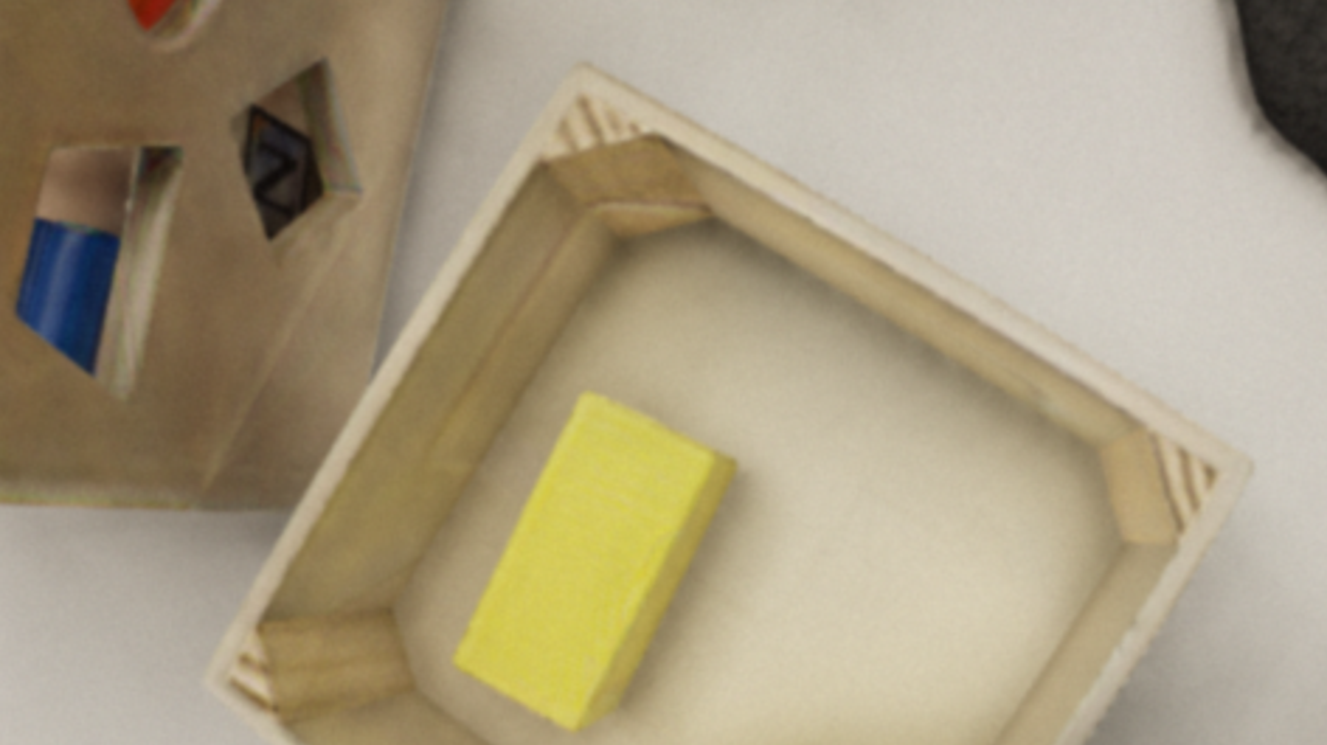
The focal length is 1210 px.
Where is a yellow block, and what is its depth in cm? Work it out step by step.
Pixel: (603, 588)
Edge pixels: (522, 705), (662, 424)
Span in the image = sqrt((662 - 522)^2 + (705 - 424)^2) = 314 px
True span: about 6.0 cm
Distance from the camera = focal length * true span / span in the image = 1210 * 6.0 / 314 = 23.1 cm
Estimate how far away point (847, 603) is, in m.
0.240
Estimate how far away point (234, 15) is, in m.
0.196
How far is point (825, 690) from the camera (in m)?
0.239
